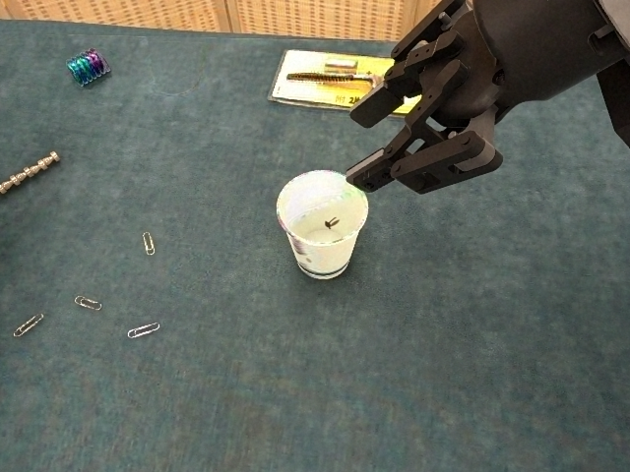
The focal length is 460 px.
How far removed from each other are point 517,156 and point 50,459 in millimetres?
542

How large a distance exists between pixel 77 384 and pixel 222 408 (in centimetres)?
13.3

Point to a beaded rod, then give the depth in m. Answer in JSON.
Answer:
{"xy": [27, 170], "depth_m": 0.524}

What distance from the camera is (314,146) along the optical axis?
0.546 meters

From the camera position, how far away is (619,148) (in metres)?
0.529

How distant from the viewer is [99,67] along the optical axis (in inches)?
23.75

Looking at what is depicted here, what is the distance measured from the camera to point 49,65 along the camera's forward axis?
63.8cm

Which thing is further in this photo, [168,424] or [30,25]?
[30,25]

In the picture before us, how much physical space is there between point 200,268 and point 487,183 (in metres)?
0.321

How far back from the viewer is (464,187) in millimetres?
507

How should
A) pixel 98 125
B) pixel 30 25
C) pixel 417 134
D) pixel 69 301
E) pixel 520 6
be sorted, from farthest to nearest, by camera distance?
pixel 30 25 > pixel 98 125 > pixel 69 301 > pixel 417 134 > pixel 520 6

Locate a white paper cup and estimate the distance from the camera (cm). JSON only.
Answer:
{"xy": [319, 221], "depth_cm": 46.6}

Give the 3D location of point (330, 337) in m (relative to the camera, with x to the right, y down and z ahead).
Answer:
(0.014, 0.093, 0.423)

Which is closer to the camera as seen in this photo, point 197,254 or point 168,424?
point 168,424

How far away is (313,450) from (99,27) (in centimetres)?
65.0

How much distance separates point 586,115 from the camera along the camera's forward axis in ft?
1.829

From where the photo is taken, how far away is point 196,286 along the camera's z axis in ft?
1.492

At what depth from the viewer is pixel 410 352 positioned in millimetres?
414

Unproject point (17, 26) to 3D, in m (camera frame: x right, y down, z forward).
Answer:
(-0.441, -0.312, 0.688)
